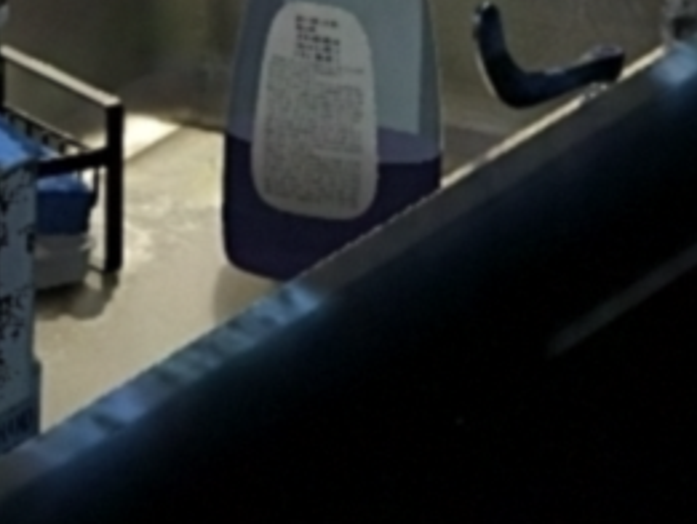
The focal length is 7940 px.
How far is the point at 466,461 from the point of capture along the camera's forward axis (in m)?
3.911

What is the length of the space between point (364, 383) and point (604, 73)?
441mm

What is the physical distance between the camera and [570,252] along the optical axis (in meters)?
3.980

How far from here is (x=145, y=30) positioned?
4.719 m

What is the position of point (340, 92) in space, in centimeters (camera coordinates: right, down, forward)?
(-0.4, -8.5, 398.0)

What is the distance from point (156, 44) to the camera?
4.727 m

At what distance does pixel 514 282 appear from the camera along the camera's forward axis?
12.881ft

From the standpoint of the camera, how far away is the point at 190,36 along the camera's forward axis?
4.731m

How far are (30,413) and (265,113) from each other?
41.6cm

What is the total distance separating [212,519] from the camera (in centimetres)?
367.2

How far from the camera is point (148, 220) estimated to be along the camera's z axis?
13.497 ft

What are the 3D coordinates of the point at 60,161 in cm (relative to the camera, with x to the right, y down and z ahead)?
(-14.5, -5.0, 399.1)
